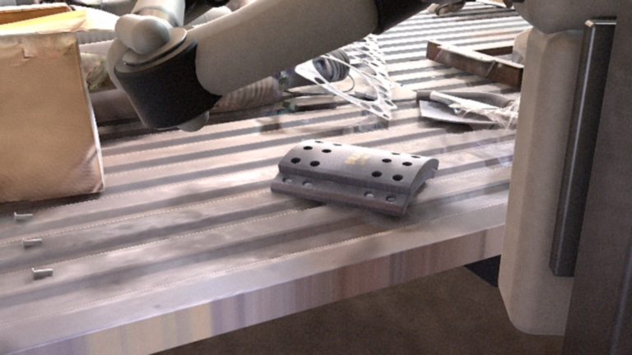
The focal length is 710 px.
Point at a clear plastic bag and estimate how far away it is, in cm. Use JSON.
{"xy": [477, 116], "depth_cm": 119.2}
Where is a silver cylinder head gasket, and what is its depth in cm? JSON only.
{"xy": [299, 70], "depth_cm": 128.6}
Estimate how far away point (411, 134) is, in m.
1.261
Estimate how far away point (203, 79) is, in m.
0.632
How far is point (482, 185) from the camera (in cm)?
104.4
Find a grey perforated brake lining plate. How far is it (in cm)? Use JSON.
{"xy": [382, 163], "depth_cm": 99.4}
